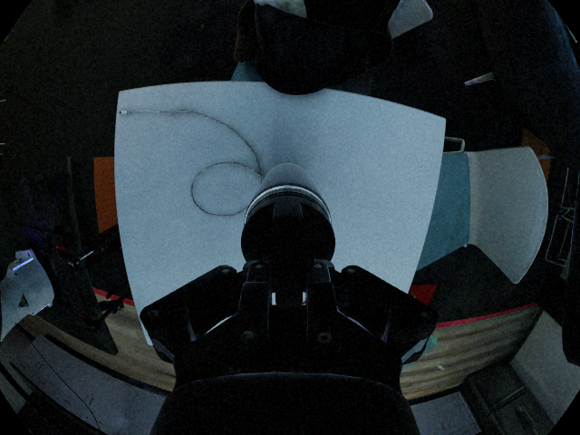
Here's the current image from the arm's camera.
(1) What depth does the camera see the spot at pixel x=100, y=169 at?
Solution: ~112.8 centimetres.
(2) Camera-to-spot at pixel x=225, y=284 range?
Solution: ~11.5 centimetres.
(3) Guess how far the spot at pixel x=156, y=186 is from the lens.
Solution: ~45.0 centimetres.
